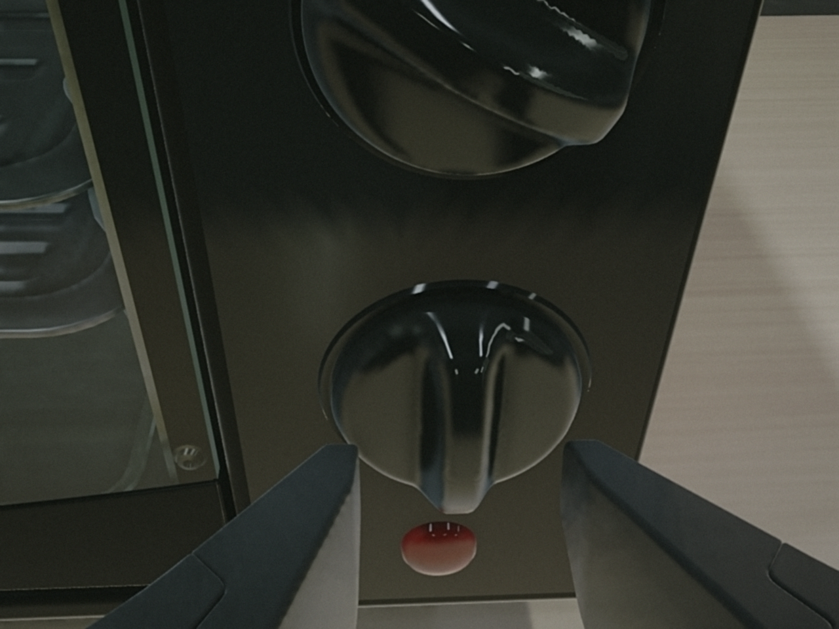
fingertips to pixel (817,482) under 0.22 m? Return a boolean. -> True
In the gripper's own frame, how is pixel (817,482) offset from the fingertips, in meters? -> Right: 0.096 m, down: 0.054 m, forward: 0.092 m
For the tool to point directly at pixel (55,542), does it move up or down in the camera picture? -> Down
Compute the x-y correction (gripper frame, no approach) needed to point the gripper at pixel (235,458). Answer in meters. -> Left: 0.033 m, down: 0.010 m
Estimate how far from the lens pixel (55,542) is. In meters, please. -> Approximately 0.151 m
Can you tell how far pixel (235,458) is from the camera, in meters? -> Approximately 0.139 m
